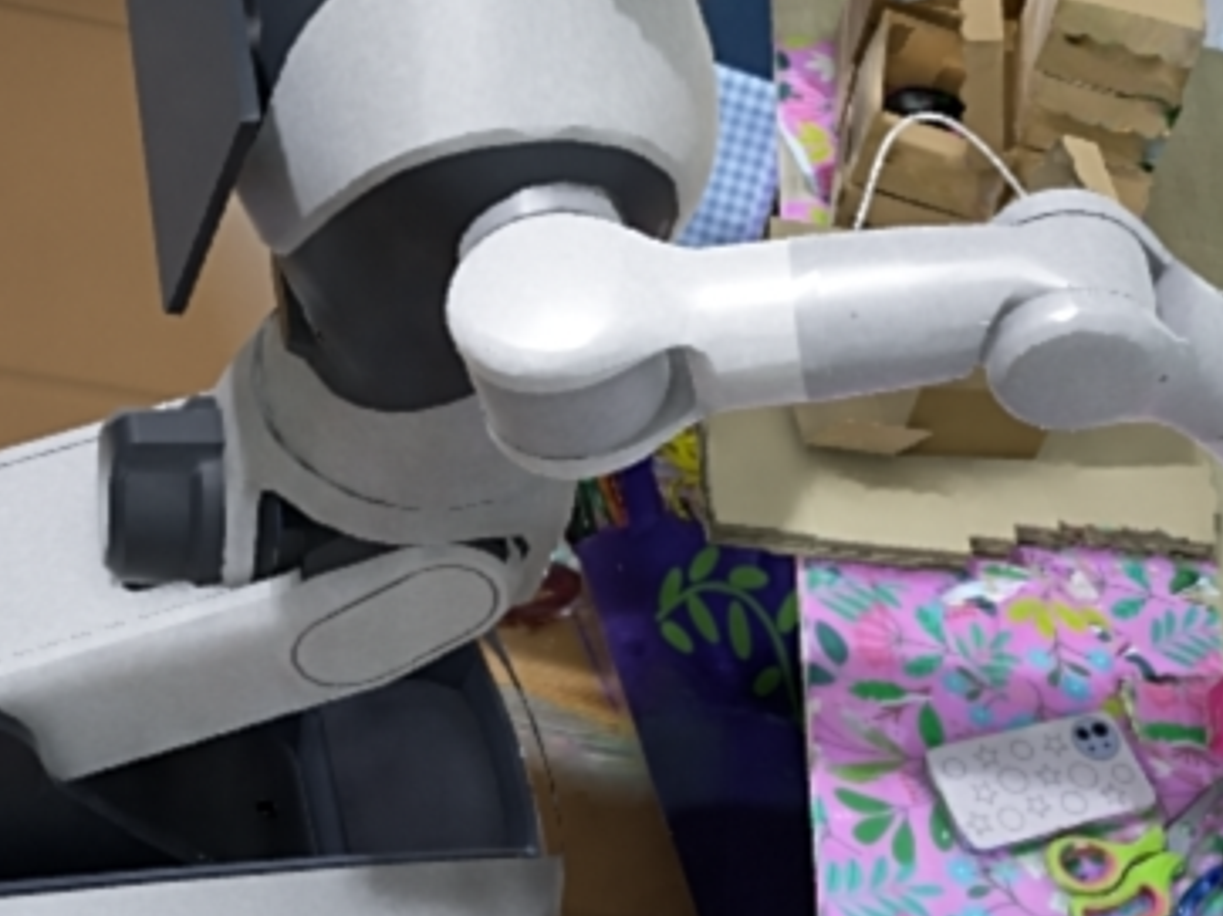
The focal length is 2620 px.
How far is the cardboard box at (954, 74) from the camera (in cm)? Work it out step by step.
Real size ≈ 12.5 cm
Edges: (858, 67), (1016, 79)
Size in the image = √((1016 − 858)² + (79 − 67)²) = 158 px
Distance = focal length × real size ÷ size in the image = 2620 × 12.5 ÷ 158 = 207.3 cm
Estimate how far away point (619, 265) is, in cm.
144.7
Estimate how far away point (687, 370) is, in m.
1.52
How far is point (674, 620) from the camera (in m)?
2.60
